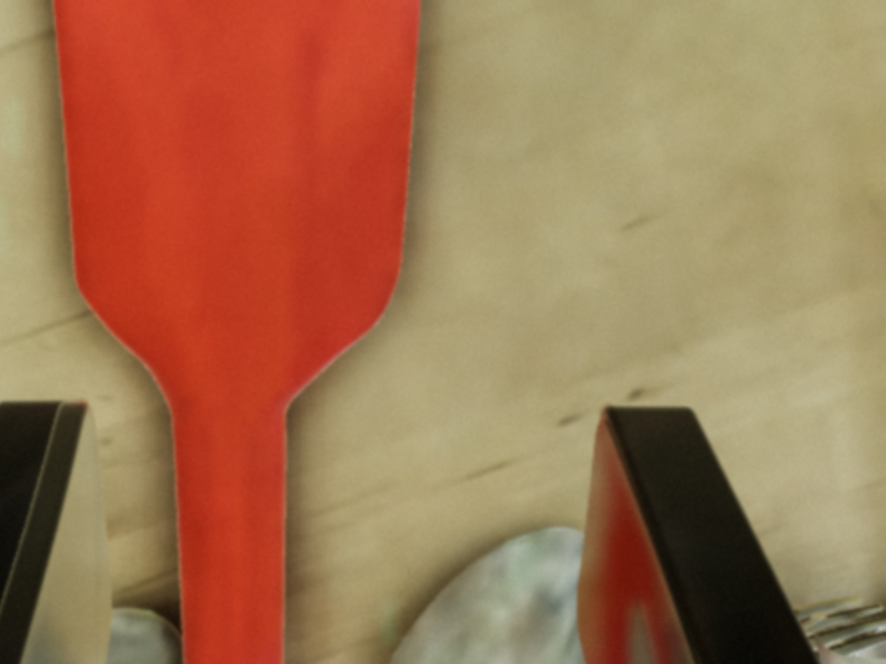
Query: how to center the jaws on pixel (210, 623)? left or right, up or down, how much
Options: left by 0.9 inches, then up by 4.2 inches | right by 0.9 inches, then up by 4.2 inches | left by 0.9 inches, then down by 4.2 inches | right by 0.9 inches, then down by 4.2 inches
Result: left by 0.9 inches, then down by 4.2 inches
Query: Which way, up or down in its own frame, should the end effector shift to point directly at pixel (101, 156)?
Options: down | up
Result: down
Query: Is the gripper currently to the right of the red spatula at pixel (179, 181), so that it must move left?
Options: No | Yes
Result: Yes
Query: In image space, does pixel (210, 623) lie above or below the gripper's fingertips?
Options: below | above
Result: below
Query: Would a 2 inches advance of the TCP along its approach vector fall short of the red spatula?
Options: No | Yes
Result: Yes
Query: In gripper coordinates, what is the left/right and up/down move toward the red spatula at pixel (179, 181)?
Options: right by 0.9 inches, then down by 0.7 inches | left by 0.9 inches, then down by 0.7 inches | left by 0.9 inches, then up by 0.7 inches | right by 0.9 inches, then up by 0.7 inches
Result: left by 0.9 inches, then down by 0.7 inches
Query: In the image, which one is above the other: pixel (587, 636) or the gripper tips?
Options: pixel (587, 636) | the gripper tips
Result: the gripper tips
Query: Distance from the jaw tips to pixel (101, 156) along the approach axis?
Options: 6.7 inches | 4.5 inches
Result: 4.5 inches
